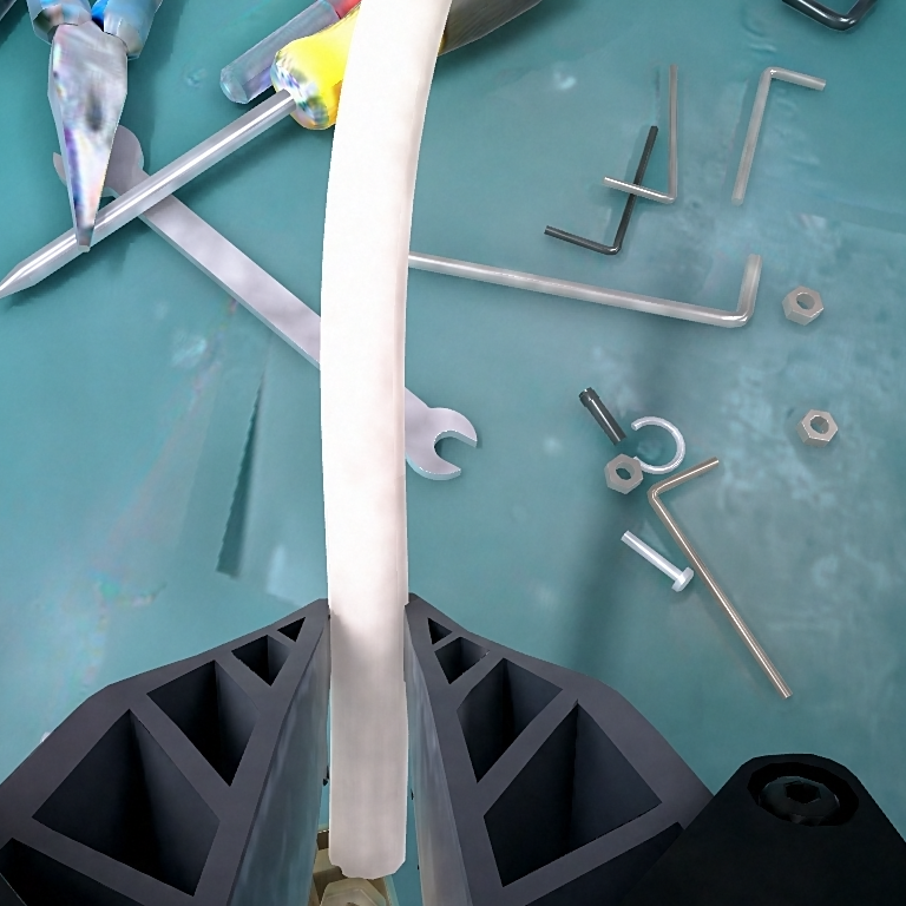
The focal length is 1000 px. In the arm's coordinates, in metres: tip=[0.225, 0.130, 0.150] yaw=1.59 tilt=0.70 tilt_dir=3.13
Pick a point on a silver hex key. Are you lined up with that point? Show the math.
Silver hex key: pixel (802, 79)
Spot straight below the gripper: (368, 760)
Offset right in the image ≈ 0.127 m
Offset up in the image ≈ 0.188 m
Image right, in the arm's axes = (cos(yaw), sin(yaw)) = (cos(1.59), sin(1.59)) = (-0.019, 1.000)
Image up, in the arm's axes = (-sin(yaw), cos(yaw)) = (-1.000, -0.019)
Move = offset right × image right + offset up × image up = 0.127 × (-0.019, 1.000) + 0.188 × (-1.000, -0.019) = (-0.190, 0.123) m
Target = tip + move = (0.225, 0.130) + (-0.190, 0.123) = (0.035, 0.253) m
Distance to move = √((-0.190)² + 0.123²) = 0.226 m
Lined up (within 0.02 m)? 0.226 ≥ 0.02, so no
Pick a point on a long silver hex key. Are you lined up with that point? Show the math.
Long silver hex key: pixel (734, 316)
Spot straight below the gripper: (368, 760)
Offset right in the image ≈ 0.093 m
Offset up in the image ≈ 0.106 m
Image right, in the arm's axes = (cos(yaw), sin(yaw)) = (cos(1.59), sin(1.59)) = (-0.019, 1.000)
Image up, in the arm's axes = (-sin(yaw), cos(yaw)) = (-1.000, -0.019)
Move = offset right × image right + offset up × image up = 0.093 × (-0.019, 1.000) + 0.106 × (-1.000, -0.019) = (-0.108, 0.091) m
Target = tip + move = (0.225, 0.130) + (-0.108, 0.091) = (0.117, 0.221) m
Distance to move = √((-0.108)² + 0.091²) = 0.141 m
Lined up (within 0.02 m)? 0.141 ≥ 0.02, so no
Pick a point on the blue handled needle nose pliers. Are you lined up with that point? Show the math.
Blue handled needle nose pliers: pixel (74, 80)
Spot straight below the gripper: (368, 760)
Offset right in the image ≈ -0.074 m
Offset up in the image ≈ 0.165 m
Image right, in the arm's axes = (cos(yaw), sin(yaw)) = (cos(1.59), sin(1.59)) = (-0.019, 1.000)
Image up, in the arm's axes = (-sin(yaw), cos(yaw)) = (-1.000, -0.019)
Move = offset right × image right + offset up × image up = -0.074 × (-0.019, 1.000) + 0.165 × (-1.000, -0.019) = (-0.164, -0.077) m
Target = tip + move = (0.225, 0.130) + (-0.164, -0.077) = (0.061, 0.053) m
Distance to move = √((-0.164)² + (-0.077)²) = 0.181 m
Lined up (within 0.02 m)? 0.181 ≥ 0.02, so no
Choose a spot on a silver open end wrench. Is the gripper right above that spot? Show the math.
Silver open end wrench: pixel (201, 248)
Spot straight below the gripper: (368, 760)
Offset right in the image ≈ -0.042 m
Offset up in the image ≈ 0.125 m
Image right, in the arm's axes = (cos(yaw), sin(yaw)) = (cos(1.59), sin(1.59)) = (-0.019, 1.000)
Image up, in the arm's axes = (-sin(yaw), cos(yaw)) = (-1.000, -0.019)
Move = offset right × image right + offset up × image up = -0.042 × (-0.019, 1.000) + 0.125 × (-1.000, -0.019) = (-0.124, -0.044) m
Target = tip + move = (0.225, 0.130) + (-0.124, -0.044) = (0.101, 0.086) m
Distance to move = √((-0.124)² + (-0.044)²) = 0.132 m
Lined up (within 0.02 m)? 0.132 ≥ 0.02, so no
